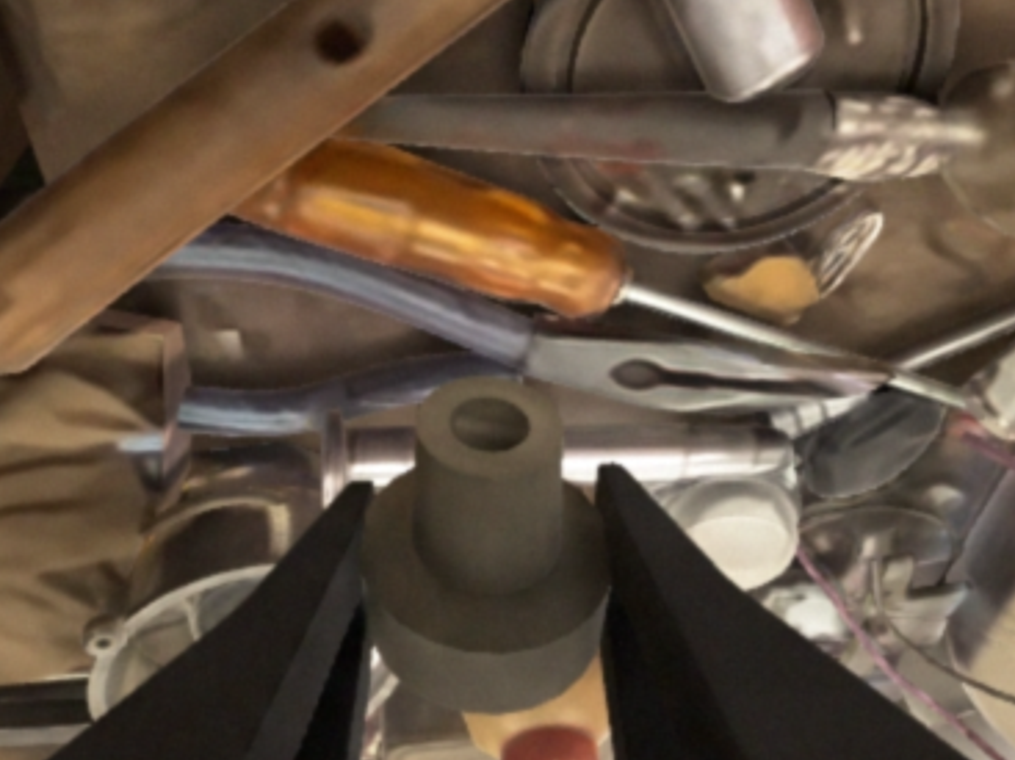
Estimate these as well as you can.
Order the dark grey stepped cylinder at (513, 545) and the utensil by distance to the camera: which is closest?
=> The dark grey stepped cylinder.
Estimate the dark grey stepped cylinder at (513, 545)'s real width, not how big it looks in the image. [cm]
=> 2.9 centimeters.
